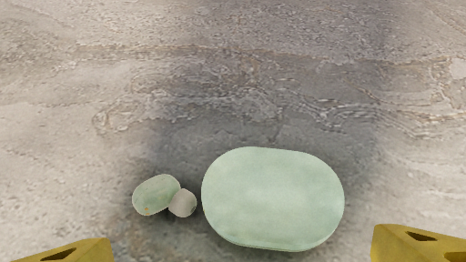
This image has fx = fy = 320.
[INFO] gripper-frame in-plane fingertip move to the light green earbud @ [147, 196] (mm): left by 41, down by 14
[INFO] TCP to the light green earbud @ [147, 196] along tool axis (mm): 45
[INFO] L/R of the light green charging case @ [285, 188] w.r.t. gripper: right
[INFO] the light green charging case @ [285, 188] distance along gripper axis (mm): 35
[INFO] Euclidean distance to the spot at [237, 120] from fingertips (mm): 93
